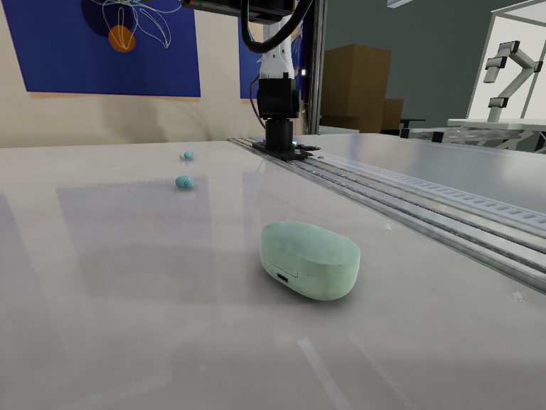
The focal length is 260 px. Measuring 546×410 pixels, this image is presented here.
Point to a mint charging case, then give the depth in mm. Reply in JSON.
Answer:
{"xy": [320, 277], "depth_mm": 124}

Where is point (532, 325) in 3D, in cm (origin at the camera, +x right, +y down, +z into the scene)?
(12.2, 5.7, 12.2)

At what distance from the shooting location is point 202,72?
2.516 ft

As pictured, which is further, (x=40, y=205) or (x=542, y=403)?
(x=40, y=205)

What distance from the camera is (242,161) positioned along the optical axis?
48.9 centimetres

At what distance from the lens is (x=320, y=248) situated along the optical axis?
13.1cm

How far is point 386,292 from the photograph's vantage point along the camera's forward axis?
143mm

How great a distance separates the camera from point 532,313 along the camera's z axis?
0.130m

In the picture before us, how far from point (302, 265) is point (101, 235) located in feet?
0.549

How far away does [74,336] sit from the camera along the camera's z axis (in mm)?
114

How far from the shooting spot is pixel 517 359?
0.106 metres

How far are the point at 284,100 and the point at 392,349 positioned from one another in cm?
48.6

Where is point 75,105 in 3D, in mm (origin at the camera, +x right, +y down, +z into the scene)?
(-521, -261, 682)

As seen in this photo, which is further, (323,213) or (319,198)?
(319,198)

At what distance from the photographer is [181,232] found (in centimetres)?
20.9

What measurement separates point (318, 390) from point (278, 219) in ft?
0.499

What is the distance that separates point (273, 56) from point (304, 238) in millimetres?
462

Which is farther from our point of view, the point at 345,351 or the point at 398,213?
the point at 398,213
